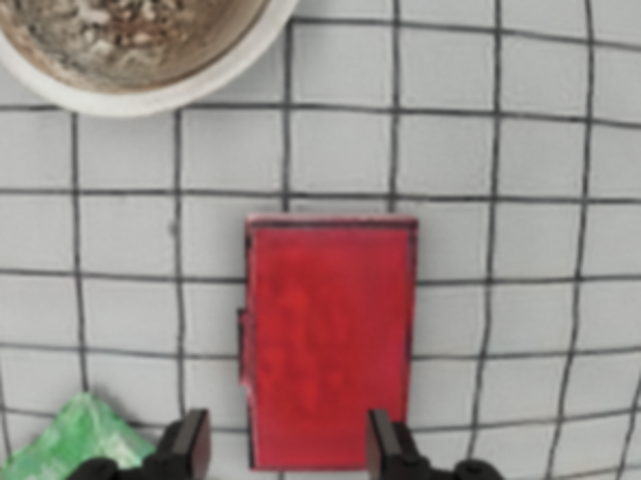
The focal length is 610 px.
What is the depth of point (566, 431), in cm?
27.8
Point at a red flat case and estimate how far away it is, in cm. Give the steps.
Pixel: (315, 349)
Edges: (239, 342), (412, 342)
Apparent span = 412 − 239 = 173 px
True span ≈ 7.5 cm
Depth = focal length × true span / apparent span = 610 × 7.5 / 173 = 26.4 cm
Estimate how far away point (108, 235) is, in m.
0.26
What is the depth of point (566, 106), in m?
0.26
